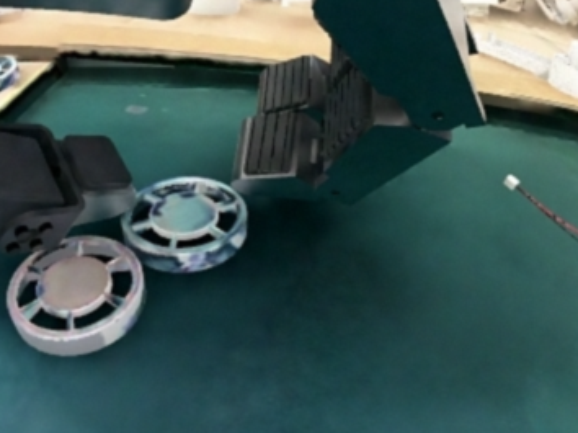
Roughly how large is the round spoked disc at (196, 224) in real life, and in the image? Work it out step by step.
Actual size ≈ 3.8 cm
Edge pixels: (122, 224), (246, 224)
Size in the image = 246 - 122 = 124 px
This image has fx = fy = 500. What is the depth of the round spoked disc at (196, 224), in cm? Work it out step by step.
Distance from the camera = focal length · actual size / size in the image = 500 · 3.8 / 124 = 15.3 cm
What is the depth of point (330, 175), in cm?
13.9
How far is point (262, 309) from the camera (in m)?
0.135
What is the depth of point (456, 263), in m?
0.150
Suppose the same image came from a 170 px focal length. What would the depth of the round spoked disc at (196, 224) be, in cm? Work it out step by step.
Distance from the camera = focal length · actual size / size in the image = 170 · 3.8 / 124 = 5.2 cm
